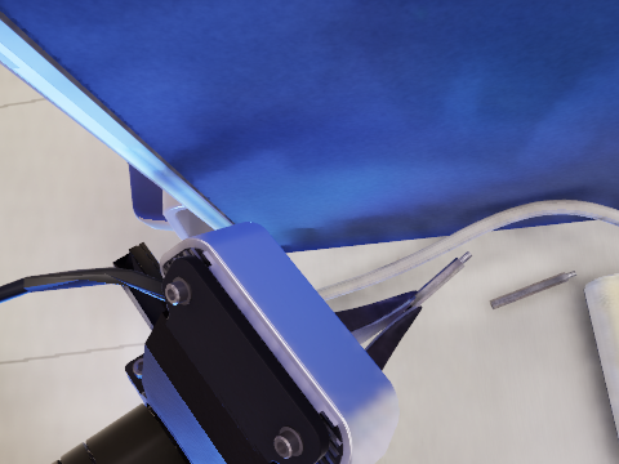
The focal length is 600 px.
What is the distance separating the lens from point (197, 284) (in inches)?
5.75

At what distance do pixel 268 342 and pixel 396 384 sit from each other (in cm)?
20.7

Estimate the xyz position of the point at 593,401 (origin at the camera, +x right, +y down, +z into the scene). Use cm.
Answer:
(15.1, 9.0, 31.2)

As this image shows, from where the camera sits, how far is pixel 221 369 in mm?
148

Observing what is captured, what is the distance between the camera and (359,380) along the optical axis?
0.470 feet

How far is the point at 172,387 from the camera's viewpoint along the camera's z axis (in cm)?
16.5

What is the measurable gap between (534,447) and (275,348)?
0.753 ft

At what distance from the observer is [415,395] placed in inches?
12.91

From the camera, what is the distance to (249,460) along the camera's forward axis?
0.15m

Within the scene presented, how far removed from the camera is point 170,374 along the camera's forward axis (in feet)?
0.54

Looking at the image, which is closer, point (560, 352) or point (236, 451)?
point (236, 451)

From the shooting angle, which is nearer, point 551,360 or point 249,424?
point 249,424

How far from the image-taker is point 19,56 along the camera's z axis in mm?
144

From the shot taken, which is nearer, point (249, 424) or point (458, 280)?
point (249, 424)

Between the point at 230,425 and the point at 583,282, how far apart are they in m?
0.25

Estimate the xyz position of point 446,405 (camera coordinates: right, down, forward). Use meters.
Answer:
(0.075, 0.095, 0.324)

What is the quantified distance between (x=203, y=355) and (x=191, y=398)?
16mm
